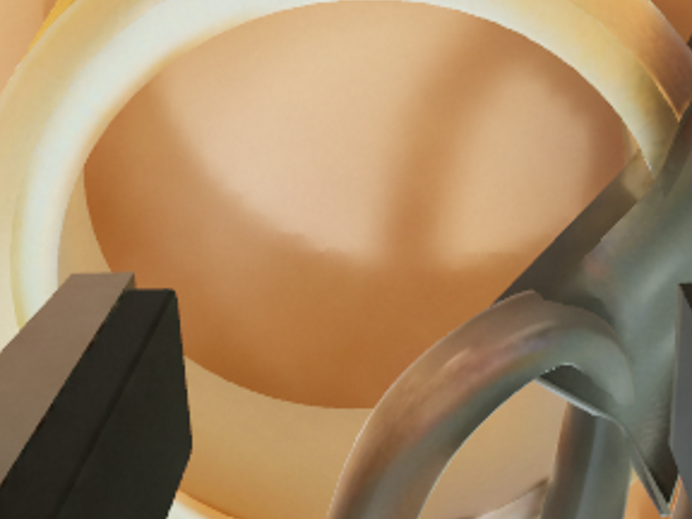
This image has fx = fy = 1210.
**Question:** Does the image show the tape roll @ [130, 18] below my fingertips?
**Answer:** No.

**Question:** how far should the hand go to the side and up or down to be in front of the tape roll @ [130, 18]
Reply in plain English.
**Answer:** Shift 31 millimeters to the left and 14 millimeters up.

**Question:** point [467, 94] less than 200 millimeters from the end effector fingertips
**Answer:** Yes.

